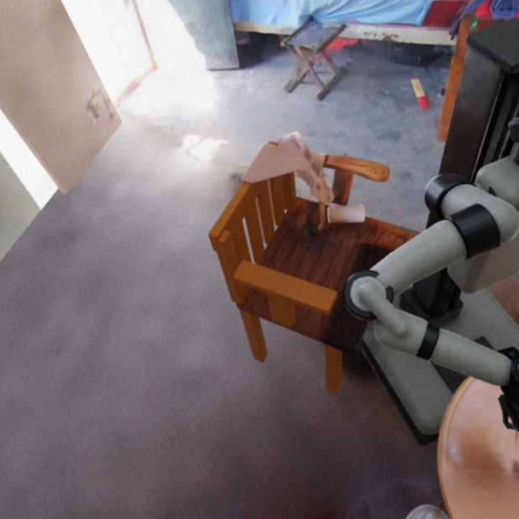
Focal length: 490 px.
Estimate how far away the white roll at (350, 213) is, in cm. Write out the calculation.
Physical size: about 12.3 cm
Endpoints: (328, 215), (364, 213)
Apparent size = sqrt((364 - 328)^2 + (215 - 213)^2) = 36 px
Distance from the camera = focal length * physical size / apparent size = 490 * 12.3 / 36 = 167.4 cm
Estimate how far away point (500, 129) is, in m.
1.010
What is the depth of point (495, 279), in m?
1.224
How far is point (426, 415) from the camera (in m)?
1.478
